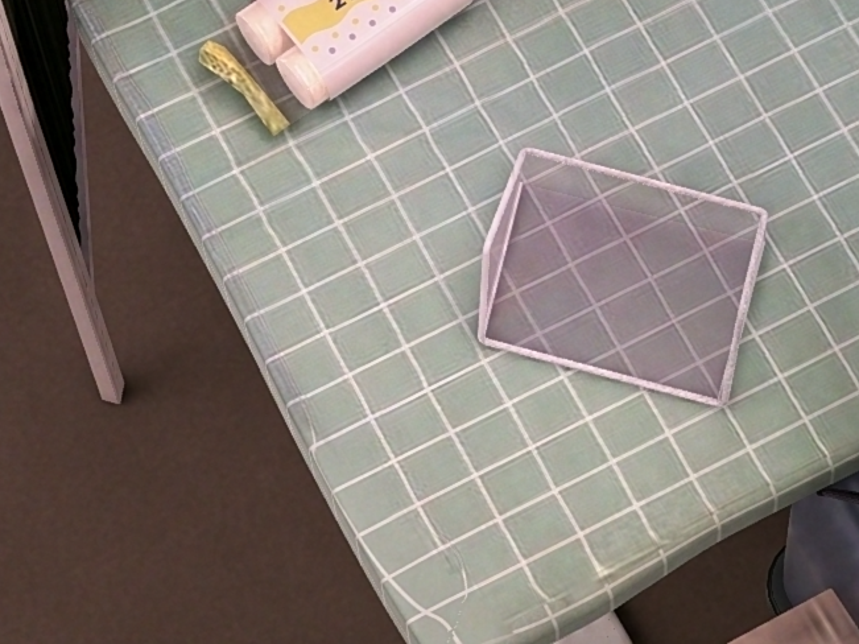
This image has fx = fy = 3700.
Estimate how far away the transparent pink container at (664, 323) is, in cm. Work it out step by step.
Real span ≈ 20.4 cm
Opposite edges: (485, 240), (747, 309)
Span in pixels = √((747 - 485)² + (309 - 240)²) = 271 px
Distance = focal length × real span / span in pixels = 3700 × 20.4 / 271 = 278.5 cm
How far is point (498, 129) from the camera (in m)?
2.84
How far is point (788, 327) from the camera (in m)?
2.76
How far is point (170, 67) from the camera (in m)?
2.88
